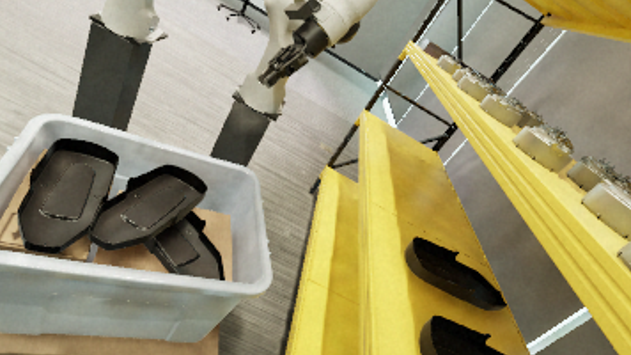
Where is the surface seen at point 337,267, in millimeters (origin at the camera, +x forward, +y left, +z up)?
(1440, -90, -365)

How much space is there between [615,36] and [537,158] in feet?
3.004

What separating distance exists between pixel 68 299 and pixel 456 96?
976 millimetres

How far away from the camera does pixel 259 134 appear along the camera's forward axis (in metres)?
1.230

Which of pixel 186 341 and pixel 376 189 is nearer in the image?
pixel 186 341

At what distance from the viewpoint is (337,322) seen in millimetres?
1217

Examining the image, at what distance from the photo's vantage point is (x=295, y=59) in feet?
2.409

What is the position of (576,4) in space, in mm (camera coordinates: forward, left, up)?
(1250, -937, 622)

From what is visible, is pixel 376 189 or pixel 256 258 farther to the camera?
pixel 376 189

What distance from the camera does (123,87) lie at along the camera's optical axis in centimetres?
119.8

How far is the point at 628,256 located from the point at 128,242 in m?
0.770

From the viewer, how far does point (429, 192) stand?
1.438 meters

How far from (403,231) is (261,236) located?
436 millimetres

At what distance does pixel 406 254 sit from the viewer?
936 millimetres

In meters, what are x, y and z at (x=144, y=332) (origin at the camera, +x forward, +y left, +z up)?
(0.851, 0.415, -0.375)

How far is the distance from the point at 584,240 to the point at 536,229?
0.216 ft

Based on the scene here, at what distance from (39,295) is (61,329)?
15.4 centimetres

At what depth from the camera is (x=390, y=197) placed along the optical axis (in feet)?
3.955

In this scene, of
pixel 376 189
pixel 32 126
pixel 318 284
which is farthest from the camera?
pixel 318 284

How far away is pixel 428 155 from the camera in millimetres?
1853

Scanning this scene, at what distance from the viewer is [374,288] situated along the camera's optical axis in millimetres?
792

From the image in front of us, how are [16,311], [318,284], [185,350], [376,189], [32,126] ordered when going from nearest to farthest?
[16,311]
[32,126]
[185,350]
[376,189]
[318,284]

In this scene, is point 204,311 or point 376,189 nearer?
point 204,311
